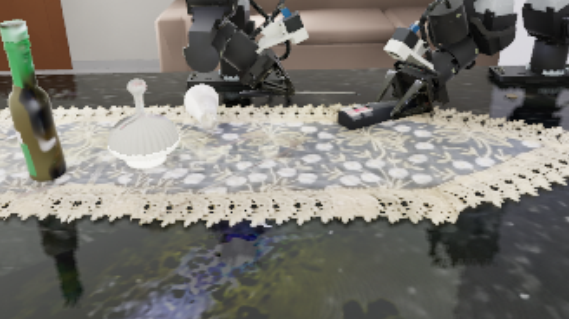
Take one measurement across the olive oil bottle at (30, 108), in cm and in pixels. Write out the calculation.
Actual size ≈ 19.7 cm
Edge pixels: (12, 41), (49, 180)
Apparent size = √((49 - 12)² + (180 - 41)²) = 144 px
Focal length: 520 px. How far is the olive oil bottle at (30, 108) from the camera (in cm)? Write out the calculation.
Depth = focal length · actual size / apparent size = 520 · 19.7 / 144 = 71.1 cm
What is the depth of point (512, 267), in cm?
53.7
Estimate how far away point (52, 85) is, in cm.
113.6
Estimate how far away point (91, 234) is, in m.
0.62
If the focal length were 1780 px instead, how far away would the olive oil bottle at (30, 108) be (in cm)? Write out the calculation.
Depth = focal length · actual size / apparent size = 1780 · 19.7 / 144 = 243.5 cm
